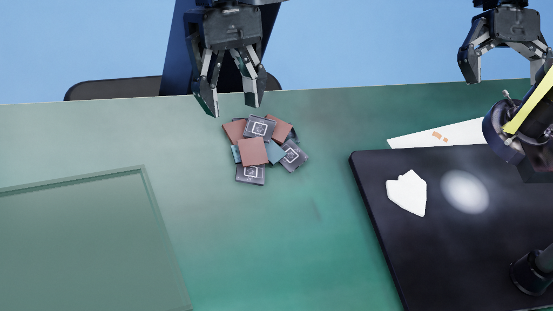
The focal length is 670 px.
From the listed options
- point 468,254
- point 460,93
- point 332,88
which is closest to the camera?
point 468,254

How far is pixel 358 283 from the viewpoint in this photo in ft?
2.81

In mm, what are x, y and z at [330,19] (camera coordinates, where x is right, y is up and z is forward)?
(193, 488, 2419)

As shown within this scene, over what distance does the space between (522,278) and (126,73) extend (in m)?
1.43

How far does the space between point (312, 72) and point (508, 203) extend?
1312 mm

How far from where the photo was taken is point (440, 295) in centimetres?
85.9

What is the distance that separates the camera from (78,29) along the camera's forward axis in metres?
2.08

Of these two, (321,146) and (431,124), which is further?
(431,124)

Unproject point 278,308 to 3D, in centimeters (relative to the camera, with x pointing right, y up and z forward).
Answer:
(0.2, -18.3, 80.6)

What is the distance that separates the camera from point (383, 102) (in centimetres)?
106.7

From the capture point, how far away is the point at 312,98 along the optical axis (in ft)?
3.39

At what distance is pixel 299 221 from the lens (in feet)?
2.92

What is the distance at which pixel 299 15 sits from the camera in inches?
94.08

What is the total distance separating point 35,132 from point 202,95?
0.749 feet

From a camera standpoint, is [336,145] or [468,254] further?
[336,145]

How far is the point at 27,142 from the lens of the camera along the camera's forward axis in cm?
85.5

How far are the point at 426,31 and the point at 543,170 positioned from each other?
1.79 metres
